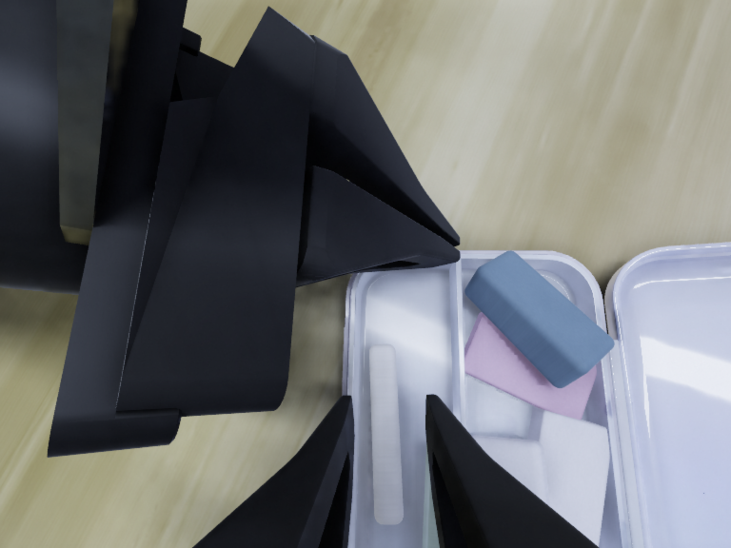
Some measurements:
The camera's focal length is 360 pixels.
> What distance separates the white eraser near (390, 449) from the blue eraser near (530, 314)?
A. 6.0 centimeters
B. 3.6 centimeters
A
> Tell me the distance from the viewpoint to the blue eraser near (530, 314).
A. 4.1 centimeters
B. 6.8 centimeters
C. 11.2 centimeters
C
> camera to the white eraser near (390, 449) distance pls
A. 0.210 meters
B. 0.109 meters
B
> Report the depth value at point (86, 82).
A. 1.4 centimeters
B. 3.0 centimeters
B
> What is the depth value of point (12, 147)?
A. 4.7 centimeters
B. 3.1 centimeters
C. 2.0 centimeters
A
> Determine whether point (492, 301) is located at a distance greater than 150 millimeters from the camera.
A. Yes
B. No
B
